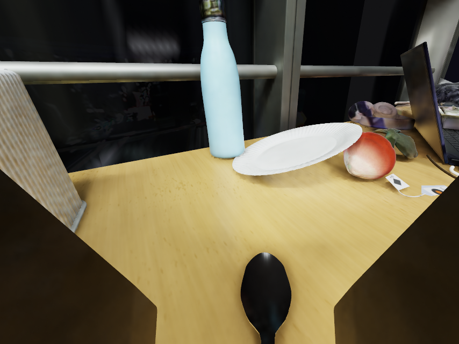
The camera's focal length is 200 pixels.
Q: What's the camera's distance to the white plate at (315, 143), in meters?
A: 0.366
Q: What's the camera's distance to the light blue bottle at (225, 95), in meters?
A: 0.342
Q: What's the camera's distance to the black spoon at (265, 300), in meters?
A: 0.151
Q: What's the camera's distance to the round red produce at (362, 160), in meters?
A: 0.292
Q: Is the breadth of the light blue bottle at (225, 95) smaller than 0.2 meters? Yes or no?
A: Yes.
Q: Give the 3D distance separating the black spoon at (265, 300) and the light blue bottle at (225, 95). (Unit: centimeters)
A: 29.1
